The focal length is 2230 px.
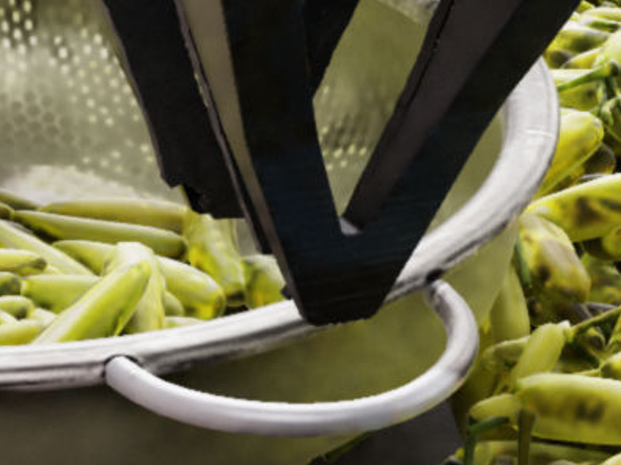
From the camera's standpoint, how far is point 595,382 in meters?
0.46

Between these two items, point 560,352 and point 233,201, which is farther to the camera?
point 560,352

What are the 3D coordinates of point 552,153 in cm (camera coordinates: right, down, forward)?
(5.0, -1.6, 45.7)

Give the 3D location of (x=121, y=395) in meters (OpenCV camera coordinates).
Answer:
(-0.033, 0.029, 0.393)

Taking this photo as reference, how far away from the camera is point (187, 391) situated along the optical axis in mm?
367

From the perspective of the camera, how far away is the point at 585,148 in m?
0.55

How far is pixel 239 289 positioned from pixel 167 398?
0.17 meters

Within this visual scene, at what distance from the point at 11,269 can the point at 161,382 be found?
0.538 ft

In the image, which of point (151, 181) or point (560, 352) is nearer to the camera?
point (560, 352)

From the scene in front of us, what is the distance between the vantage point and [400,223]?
0.31 meters

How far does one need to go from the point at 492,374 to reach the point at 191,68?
0.678ft

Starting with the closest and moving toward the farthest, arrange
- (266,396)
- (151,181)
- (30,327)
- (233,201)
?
(233,201) < (266,396) < (30,327) < (151,181)

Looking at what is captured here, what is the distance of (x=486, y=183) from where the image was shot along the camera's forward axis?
1.452 ft

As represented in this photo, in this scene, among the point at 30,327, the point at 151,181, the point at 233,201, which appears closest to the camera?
the point at 233,201

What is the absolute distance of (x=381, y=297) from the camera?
31.4cm

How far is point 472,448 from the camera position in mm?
460

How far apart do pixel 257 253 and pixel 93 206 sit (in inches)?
1.68

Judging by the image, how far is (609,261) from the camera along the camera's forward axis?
1.759 ft

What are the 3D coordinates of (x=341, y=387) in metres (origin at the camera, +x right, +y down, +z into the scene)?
(0.006, 0.029, 0.418)

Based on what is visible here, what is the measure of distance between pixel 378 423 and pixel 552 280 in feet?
0.46

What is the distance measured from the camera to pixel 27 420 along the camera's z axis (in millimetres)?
390

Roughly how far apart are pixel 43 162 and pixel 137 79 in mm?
268

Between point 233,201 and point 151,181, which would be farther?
point 151,181
